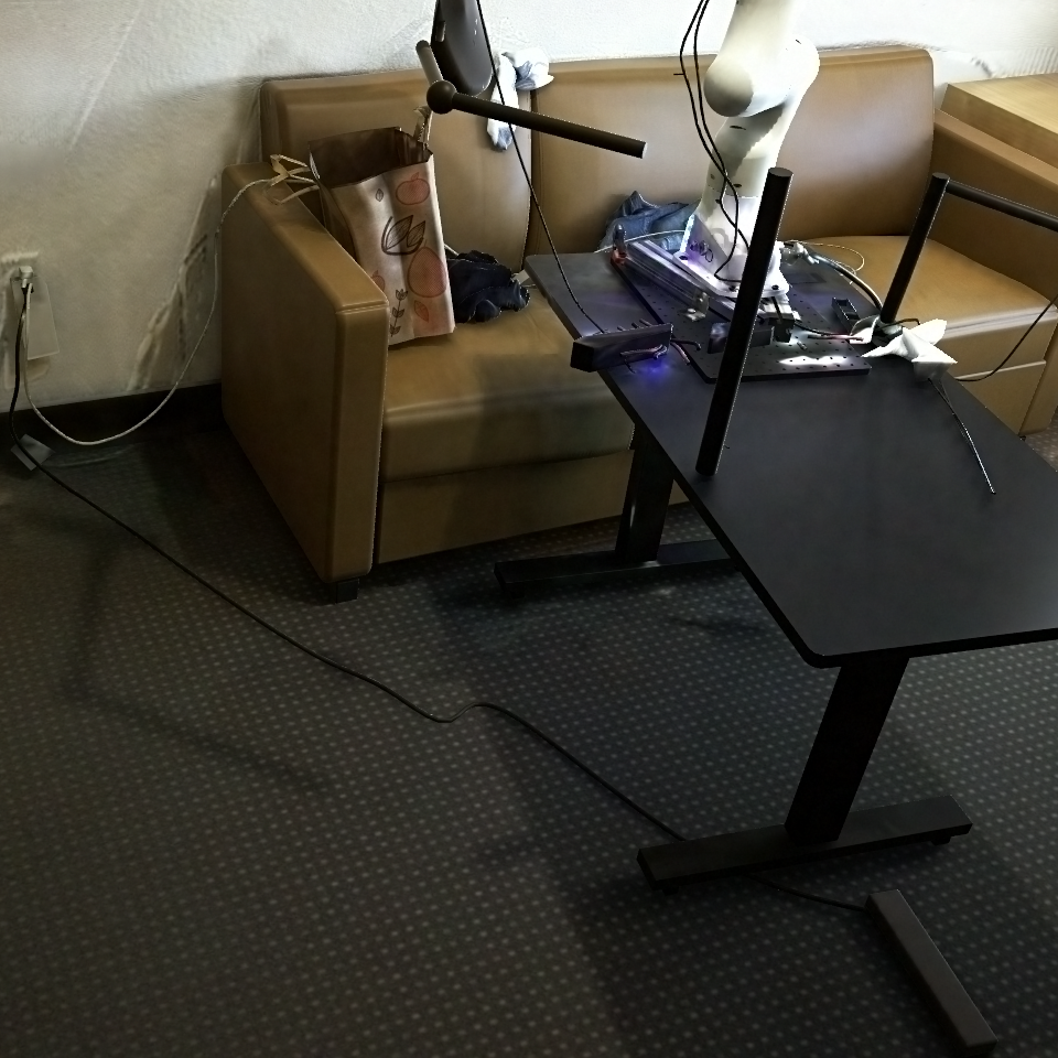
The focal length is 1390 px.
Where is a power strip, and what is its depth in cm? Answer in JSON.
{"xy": [915, 948], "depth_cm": 226.9}
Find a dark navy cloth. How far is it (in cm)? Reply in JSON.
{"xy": [481, 289], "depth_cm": 292.5}
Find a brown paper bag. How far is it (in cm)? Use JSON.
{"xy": [376, 225], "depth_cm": 270.6}
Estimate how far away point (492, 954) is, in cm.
222.9
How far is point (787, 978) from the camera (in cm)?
223.9
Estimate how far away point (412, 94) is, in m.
2.98
